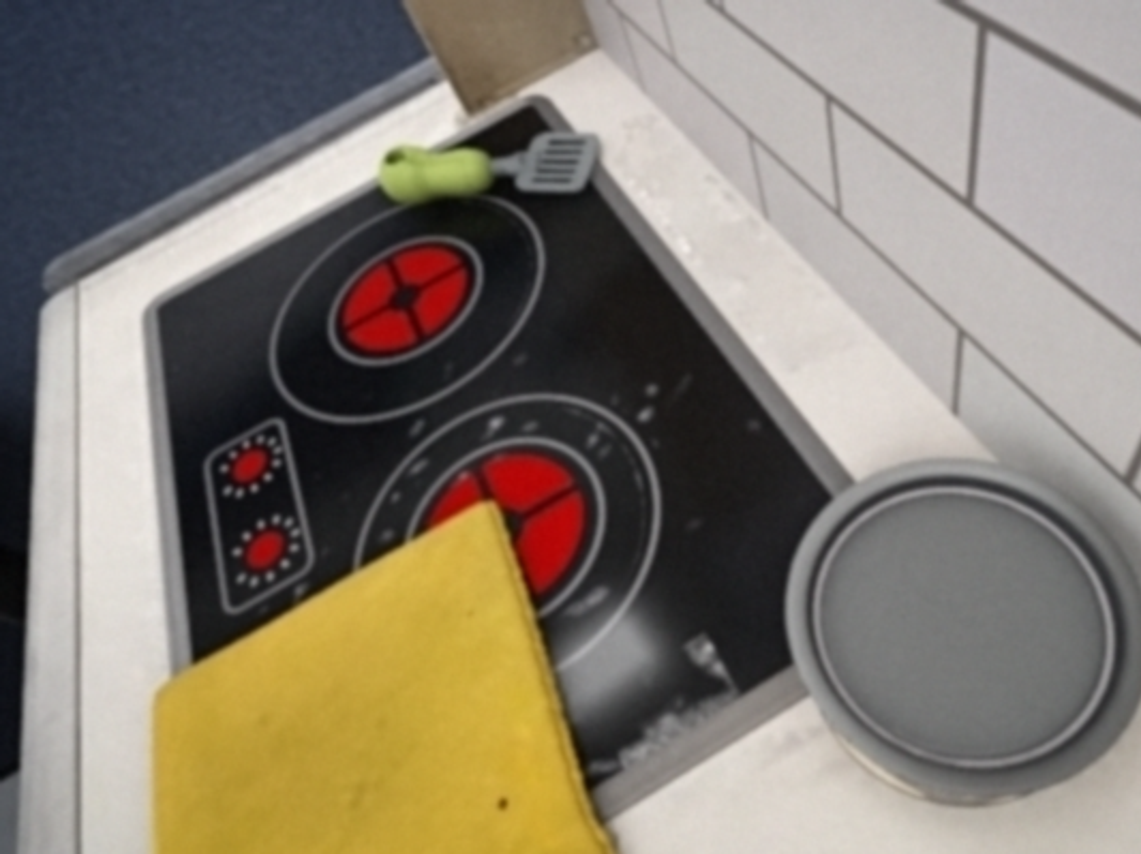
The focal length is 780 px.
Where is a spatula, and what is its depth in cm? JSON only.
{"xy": [452, 172], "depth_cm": 30.7}
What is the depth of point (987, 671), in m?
0.15
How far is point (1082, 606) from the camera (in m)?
0.15
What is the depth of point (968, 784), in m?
0.14
